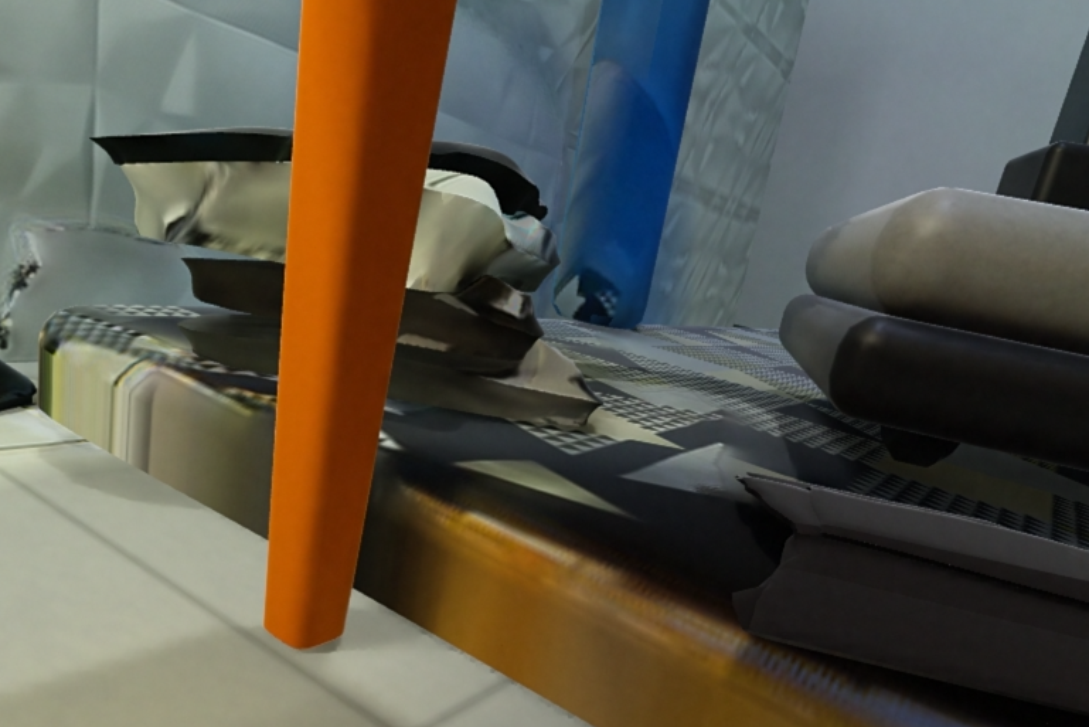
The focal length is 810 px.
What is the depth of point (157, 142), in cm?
48.8
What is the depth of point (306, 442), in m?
0.35
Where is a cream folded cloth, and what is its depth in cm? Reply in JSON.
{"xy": [217, 192], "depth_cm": 47.9}
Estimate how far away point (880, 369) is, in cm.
50.8
